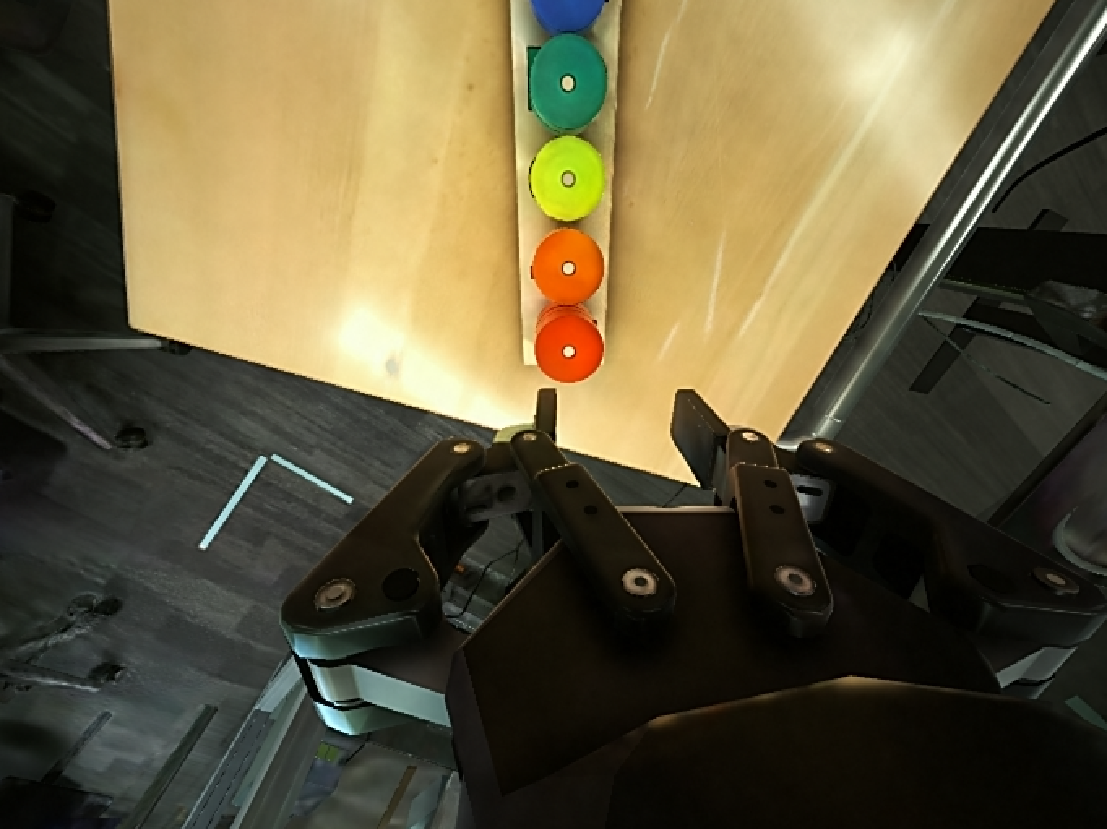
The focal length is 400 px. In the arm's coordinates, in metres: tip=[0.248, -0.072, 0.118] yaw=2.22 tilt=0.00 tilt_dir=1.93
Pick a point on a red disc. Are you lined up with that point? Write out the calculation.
Red disc: at (590, 352)
Going straight down, the gripper lands at: (596, 363)
Offset right in the picture ≈ -0.004 m
Offset up in the picture ≈ 0.005 m
Picture right, in the arm's axes = (cos(yaw), sin(yaw)) = (cos(2.22), sin(2.22)) = (-0.605, 0.797)
Picture up, in the arm's axes = (-sin(yaw), cos(yaw)) = (-0.797, -0.605)
Move = offset right * picture right + offset up * picture up = -0.004 * (-0.605, 0.797) + 0.005 * (-0.797, -0.605) = (-0.002, -0.006) m
New position = tip + move = (0.248, -0.072) + (-0.002, -0.006) = (0.246, -0.078) m
Distance to move = sqrt((-0.002)^2 + (-0.006)^2) = 0.006 m
Lined up (within 0.02 m)? 0.006 < 0.02, so yes
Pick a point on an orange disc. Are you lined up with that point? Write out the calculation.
Orange disc: at (585, 247)
Going straight down, the gripper lands at: (596, 363)
Offset right in the picture ≈ -0.007 m
Offset up in the picture ≈ 0.057 m
Picture right, in the arm's axes = (cos(yaw), sin(yaw)) = (cos(2.22), sin(2.22)) = (-0.605, 0.797)
Picture up, in the arm's axes = (-sin(yaw), cos(yaw)) = (-0.797, -0.605)
Move = offset right * picture right + offset up * picture up = -0.007 * (-0.605, 0.797) + 0.057 * (-0.797, -0.605) = (-0.041, -0.040) m
New position = tip + move = (0.248, -0.072) + (-0.041, -0.040) = (0.207, -0.112) m
Distance to move = sqrt((-0.041)^2 + (-0.040)^2) = 0.057 m
Lined up (within 0.02 m)? 0.057 >= 0.02, so no
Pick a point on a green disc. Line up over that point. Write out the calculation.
Green disc: at (586, 98)
Going straight down, the gripper lands at: (596, 363)
Offset right in the picture ≈ -0.007 m
Offset up in the picture ≈ 0.123 m
Picture right, in the arm's axes = (cos(yaw), sin(yaw)) = (cos(2.22), sin(2.22)) = (-0.605, 0.797)
Picture up, in the arm's axes = (-sin(yaw), cos(yaw)) = (-0.797, -0.605)
Move = offset right * picture right + offset up * picture up = -0.007 * (-0.605, 0.797) + 0.123 * (-0.797, -0.605) = (-0.094, -0.080) m
New position = tip + move = (0.248, -0.072) + (-0.094, -0.080) = (0.154, -0.152) m
Distance to move = sqrt((-0.094)^2 + (-0.080)^2) = 0.123 m
Lined up before moving (within 0.02 m)? 0.123 >= 0.02, so no
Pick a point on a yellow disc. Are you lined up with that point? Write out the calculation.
Yellow disc: at (588, 187)
Going straight down, the gripper lands at: (596, 363)
Offset right in the picture ≈ -0.006 m
Offset up in the picture ≈ 0.085 m
Picture right, in the arm's axes = (cos(yaw), sin(yaw)) = (cos(2.22), sin(2.22)) = (-0.605, 0.797)
Picture up, in the arm's axes = (-sin(yaw), cos(yaw)) = (-0.797, -0.605)
Move = offset right * picture right + offset up * picture up = -0.006 * (-0.605, 0.797) + 0.085 * (-0.797, -0.605) = (-0.064, -0.056) m
New position = tip + move = (0.248, -0.072) + (-0.064, -0.056) = (0.184, -0.128) m
Distance to move = sqrt((-0.064)^2 + (-0.056)^2) = 0.085 m
Lined up (within 0.02 m)? 0.085 >= 0.02, so no
